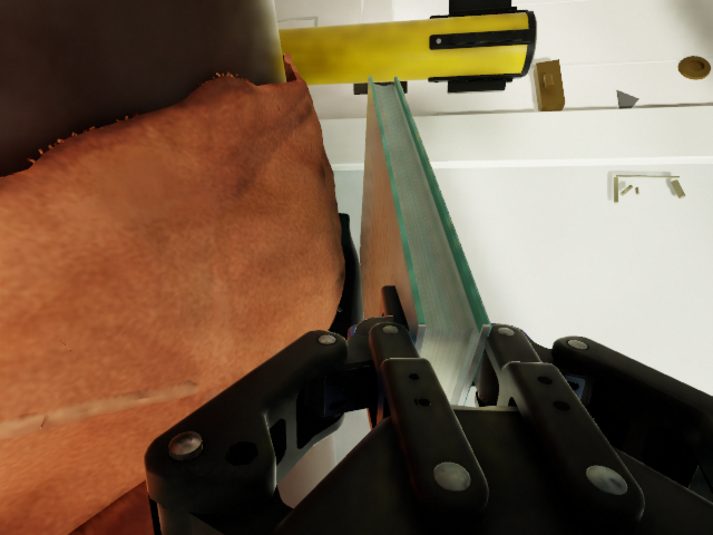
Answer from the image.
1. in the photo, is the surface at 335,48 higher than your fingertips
Yes.
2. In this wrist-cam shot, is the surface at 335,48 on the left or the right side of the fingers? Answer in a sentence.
To grasp the surface at 335,48, the jaws have to slide left.
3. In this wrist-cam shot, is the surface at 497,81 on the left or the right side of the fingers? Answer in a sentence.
To grasp the surface at 497,81, the jaws have to slide right.
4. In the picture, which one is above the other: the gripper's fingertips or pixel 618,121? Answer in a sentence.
In the picture, pixel 618,121 is above the gripper's fingertips.
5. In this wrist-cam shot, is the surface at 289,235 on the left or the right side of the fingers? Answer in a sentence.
To grasp the surface at 289,235, the jaws have to slide left.
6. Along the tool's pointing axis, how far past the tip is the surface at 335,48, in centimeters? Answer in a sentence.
The axial distance from the jaws to the surface at 335,48 is 37.7 cm.
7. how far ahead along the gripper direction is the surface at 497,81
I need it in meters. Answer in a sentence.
In the pointing direction, the distance still to close between the jaws and the surface at 497,81 is 0.369 m.
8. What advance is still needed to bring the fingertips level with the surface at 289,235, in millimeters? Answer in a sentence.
Ignoring sideways offset, the surface at 289,235 is ahead of the fingertips along the approach axis by 27 mm.
